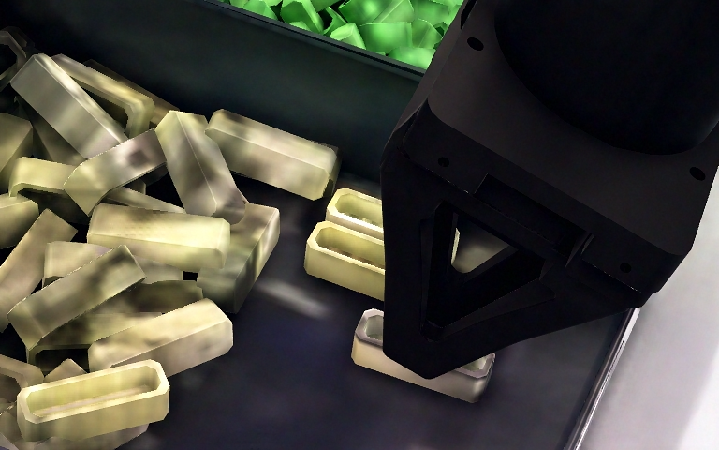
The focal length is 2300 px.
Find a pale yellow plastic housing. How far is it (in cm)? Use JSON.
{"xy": [361, 262], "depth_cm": 60.3}
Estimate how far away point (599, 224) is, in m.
0.486
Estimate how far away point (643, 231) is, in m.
0.487
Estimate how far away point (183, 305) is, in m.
0.586
